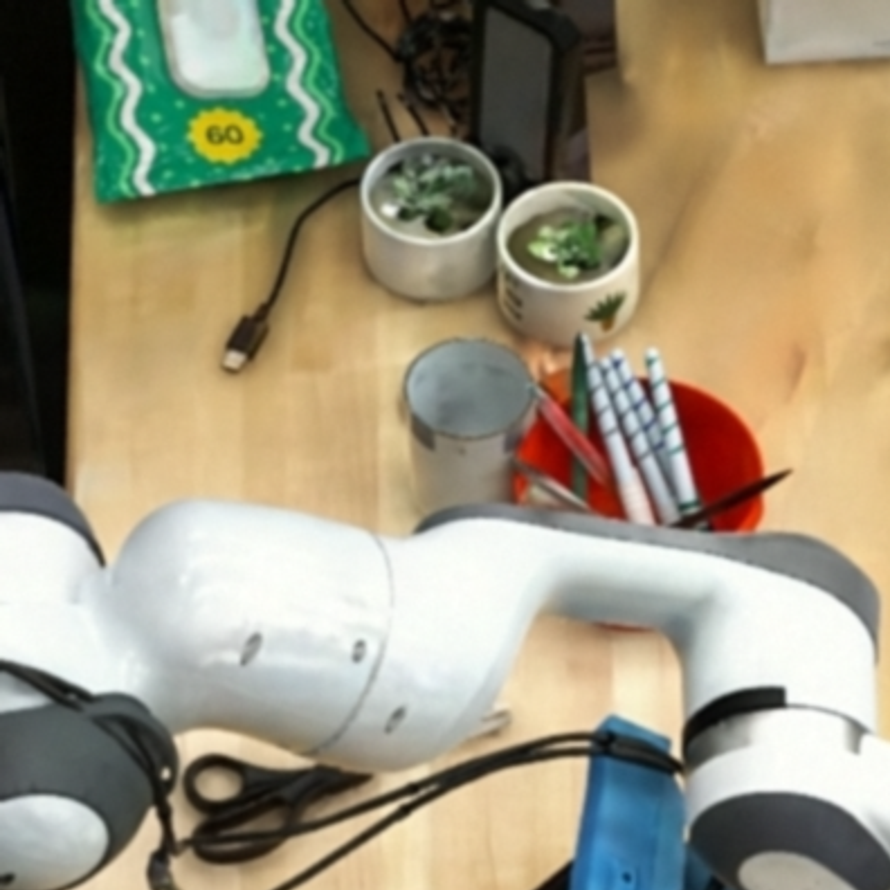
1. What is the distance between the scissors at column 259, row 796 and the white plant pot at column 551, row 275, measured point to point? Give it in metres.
0.38
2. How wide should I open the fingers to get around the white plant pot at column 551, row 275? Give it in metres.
0.08
